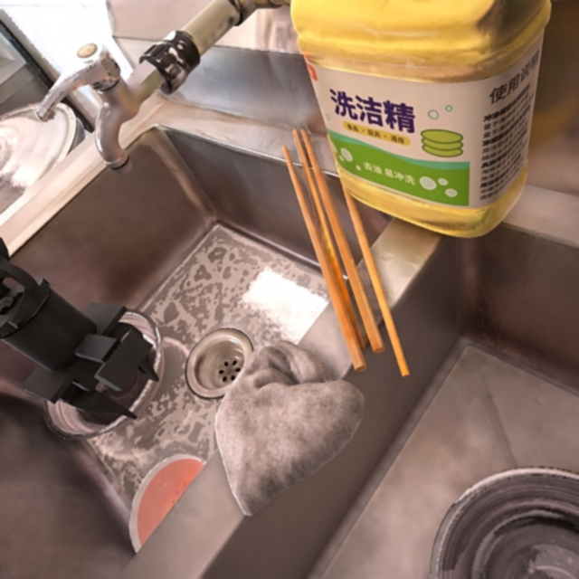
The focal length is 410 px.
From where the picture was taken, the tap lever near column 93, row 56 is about 0.285 meters away.
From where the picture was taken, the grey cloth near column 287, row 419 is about 0.276 meters away.
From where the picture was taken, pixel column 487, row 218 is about 0.296 meters away.
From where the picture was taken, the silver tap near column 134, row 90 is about 0.323 meters away.
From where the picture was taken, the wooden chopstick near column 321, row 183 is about 0.421 meters away.
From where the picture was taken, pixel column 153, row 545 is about 0.288 meters away.
